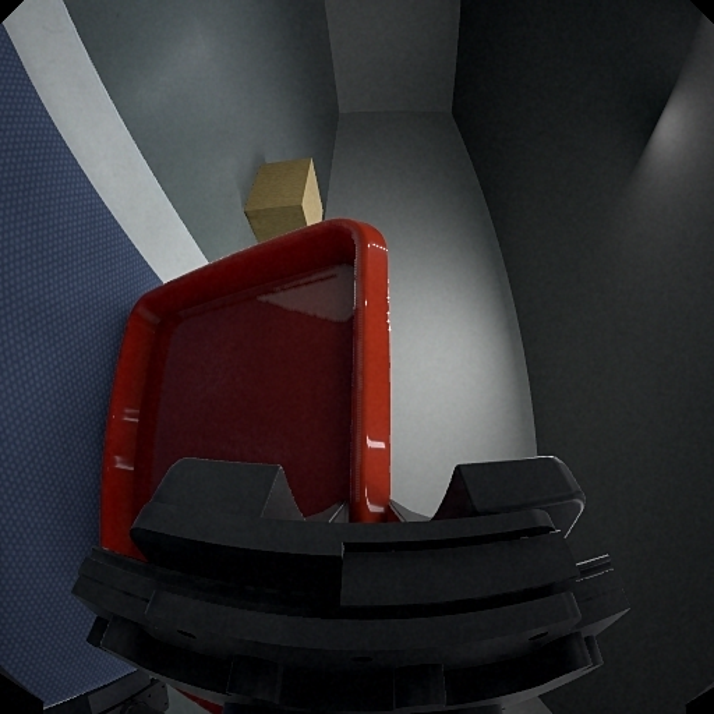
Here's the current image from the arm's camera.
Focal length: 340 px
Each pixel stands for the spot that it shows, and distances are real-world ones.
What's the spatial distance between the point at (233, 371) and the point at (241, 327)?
1.3 in
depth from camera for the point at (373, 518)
5.2 in
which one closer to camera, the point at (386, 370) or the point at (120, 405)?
the point at (386, 370)
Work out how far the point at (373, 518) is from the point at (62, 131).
15.4 in
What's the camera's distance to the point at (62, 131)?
6.8 in
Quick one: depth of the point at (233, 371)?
8.8 in
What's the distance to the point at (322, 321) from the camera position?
8.0 in
